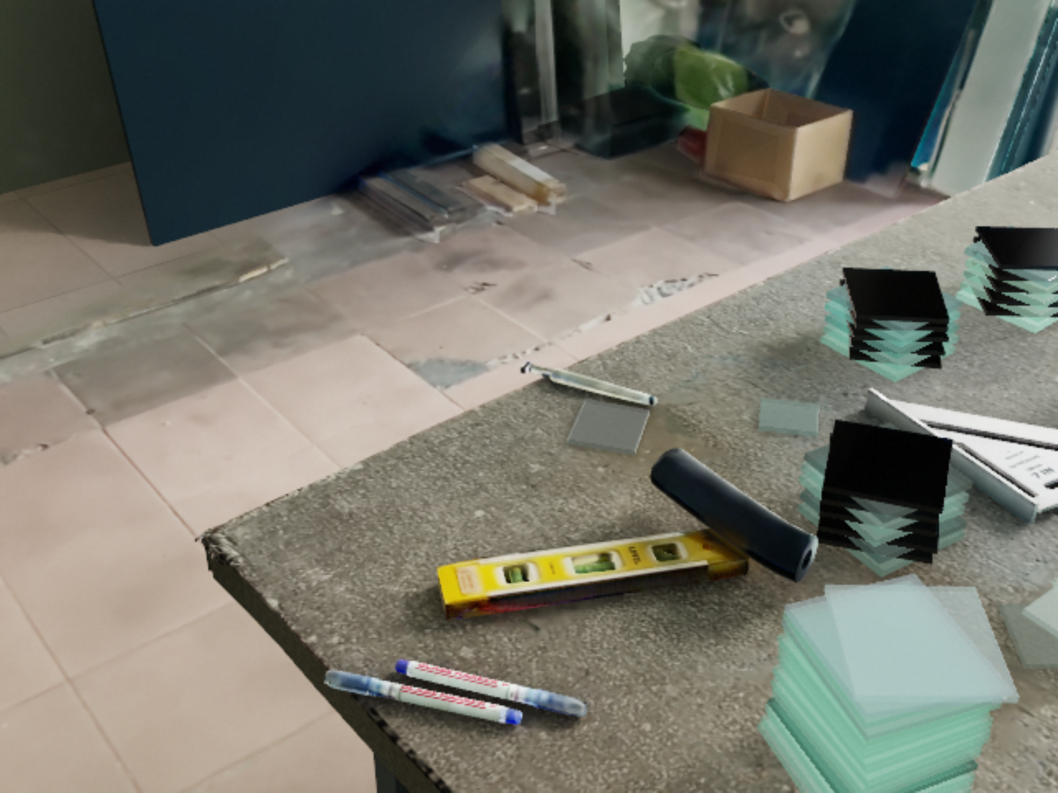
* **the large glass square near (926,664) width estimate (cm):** 9.5
